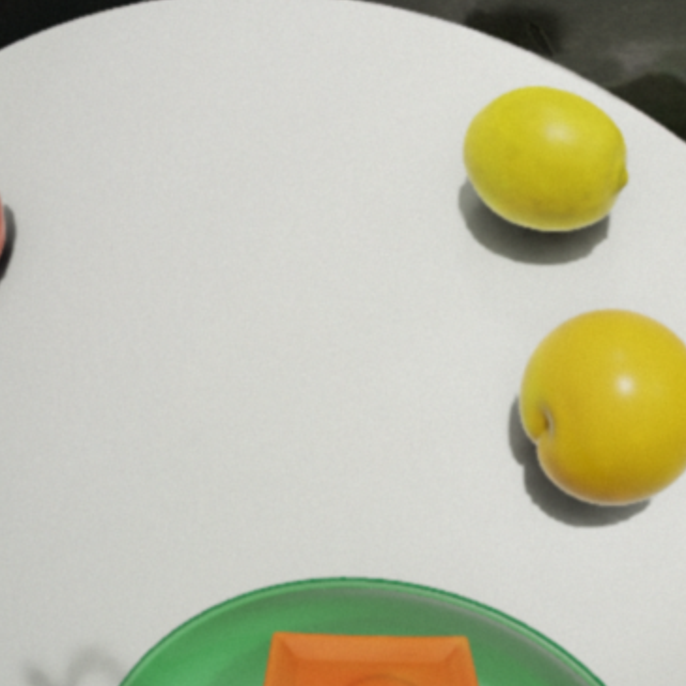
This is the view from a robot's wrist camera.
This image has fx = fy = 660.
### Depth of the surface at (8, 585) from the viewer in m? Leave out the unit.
0.258

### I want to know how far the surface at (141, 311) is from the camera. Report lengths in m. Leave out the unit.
0.285

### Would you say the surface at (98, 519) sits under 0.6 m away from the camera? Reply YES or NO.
YES

